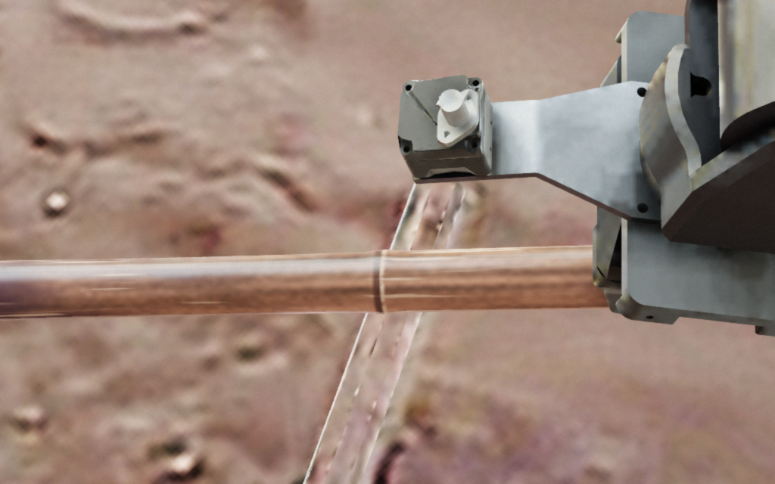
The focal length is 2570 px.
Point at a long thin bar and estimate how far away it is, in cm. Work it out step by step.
Location: (356, 398)
Edges: (338, 389), (388, 407)
Size in pixels = √((388 - 338)² + (407 - 389)²) = 53 px
Real size ≈ 2.0 cm
Distance = focal length × real size / size in pixels = 2570 × 2.0 / 53 = 97.0 cm
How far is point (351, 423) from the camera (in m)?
0.966
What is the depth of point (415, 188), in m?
1.005
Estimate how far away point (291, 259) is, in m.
0.907
